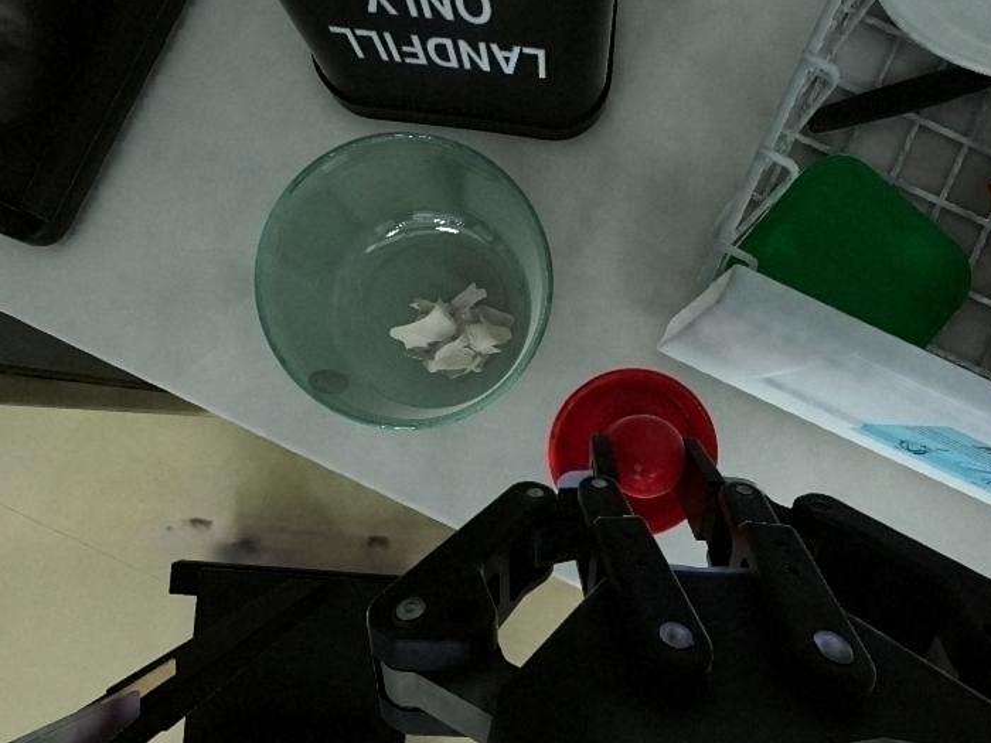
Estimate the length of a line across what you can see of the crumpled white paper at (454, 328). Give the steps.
Real span: about 5.4 cm
Edges: (427, 368), (483, 288)
Span in the image = sqrt((483 - 427)^2 + (368 - 288)^2) = 98 px
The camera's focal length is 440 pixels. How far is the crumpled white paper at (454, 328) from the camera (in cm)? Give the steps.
Depth = focal length * real span / span in the image = 440 * 5.4 / 98 = 24.2 cm
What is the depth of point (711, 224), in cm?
28.7
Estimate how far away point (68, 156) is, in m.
0.262
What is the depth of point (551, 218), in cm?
28.5
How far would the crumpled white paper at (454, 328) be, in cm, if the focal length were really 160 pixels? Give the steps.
Depth = focal length * real span / span in the image = 160 * 5.4 / 98 = 8.8 cm
